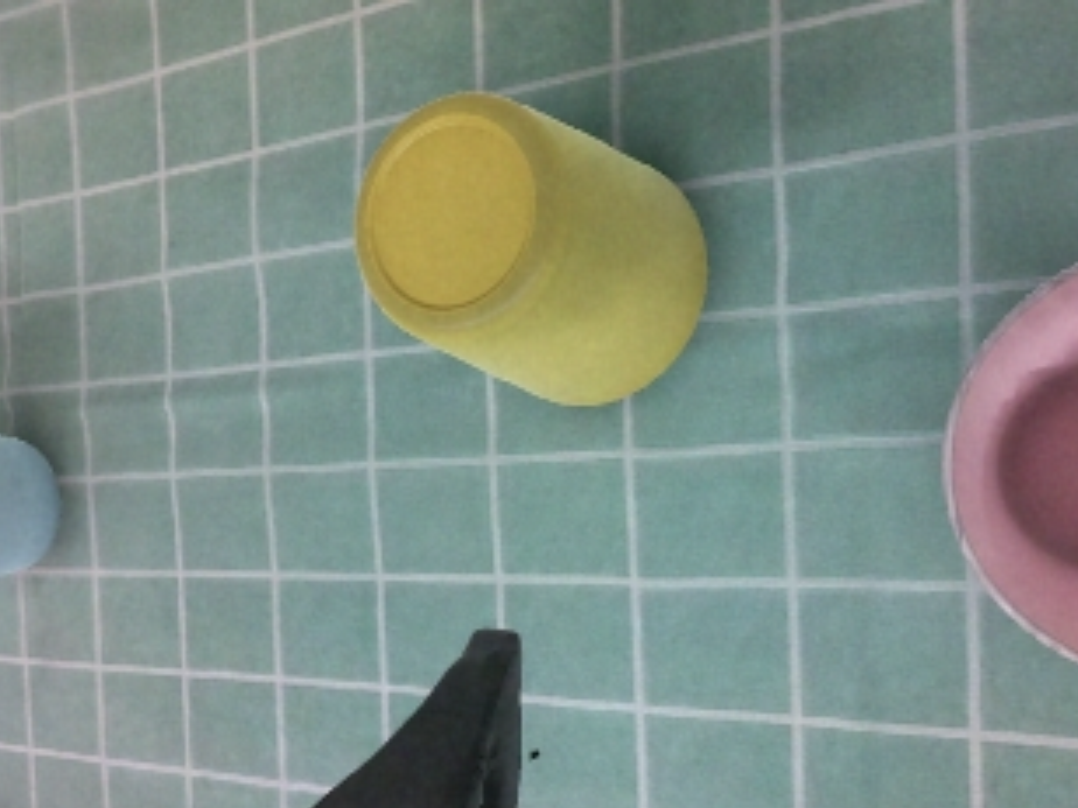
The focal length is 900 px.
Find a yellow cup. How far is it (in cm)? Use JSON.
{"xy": [477, 173], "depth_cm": 20.1}
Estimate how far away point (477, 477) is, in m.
0.297
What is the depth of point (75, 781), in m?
0.385
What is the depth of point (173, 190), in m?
0.349
